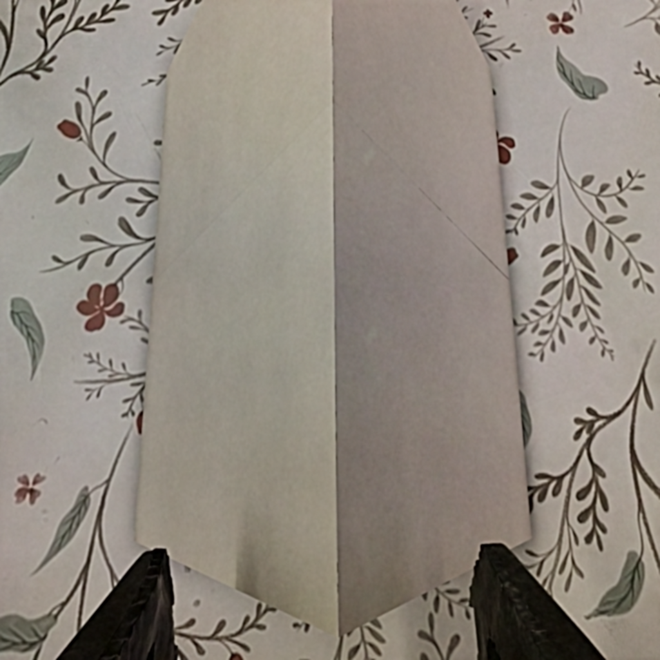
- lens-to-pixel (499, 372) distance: 18.3 centimetres.
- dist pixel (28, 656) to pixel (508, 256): 22.1 centimetres.
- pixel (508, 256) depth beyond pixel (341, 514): 12.6 centimetres.
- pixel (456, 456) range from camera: 13.8 centimetres.
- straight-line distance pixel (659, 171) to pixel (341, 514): 21.1 centimetres.
